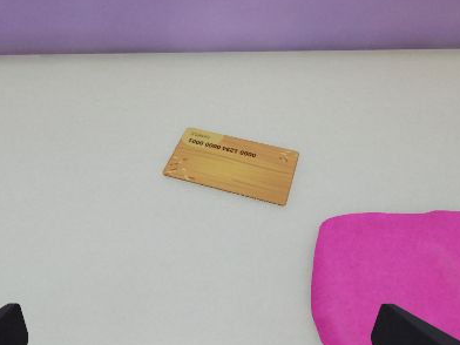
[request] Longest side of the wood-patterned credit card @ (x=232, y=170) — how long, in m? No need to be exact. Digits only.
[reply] 0.09
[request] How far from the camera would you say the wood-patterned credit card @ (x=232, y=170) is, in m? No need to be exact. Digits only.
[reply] 0.28
